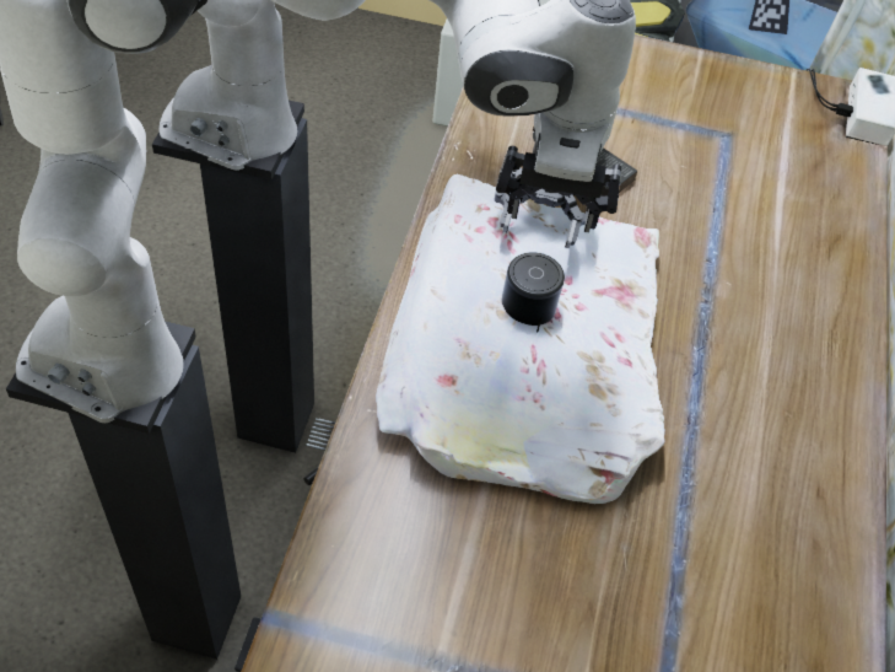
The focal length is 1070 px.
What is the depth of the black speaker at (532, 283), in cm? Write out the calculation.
Physical size ≈ 10.0 cm
Endpoints: (522, 322), (541, 253)
Apparent size = √((541 - 522)² + (322 - 253)²) = 72 px
Depth = focal length × physical size / apparent size = 1070 × 10.0 / 72 = 148.6 cm
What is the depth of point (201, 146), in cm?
172.5
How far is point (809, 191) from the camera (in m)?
1.763
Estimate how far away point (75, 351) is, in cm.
137.3
